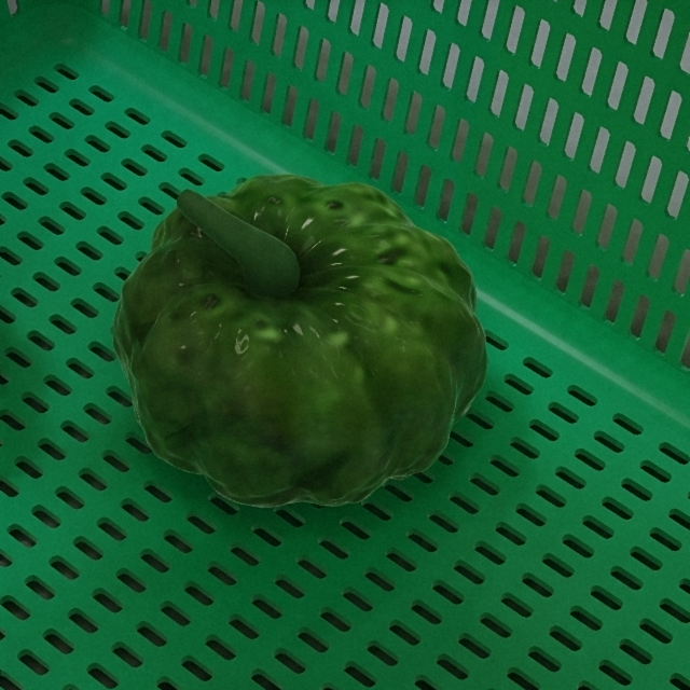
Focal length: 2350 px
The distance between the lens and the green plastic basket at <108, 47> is 63.8cm.
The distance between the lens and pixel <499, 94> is 64.1cm.
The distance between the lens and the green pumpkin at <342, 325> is 50.4cm.
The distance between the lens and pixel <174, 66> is 62.7cm.
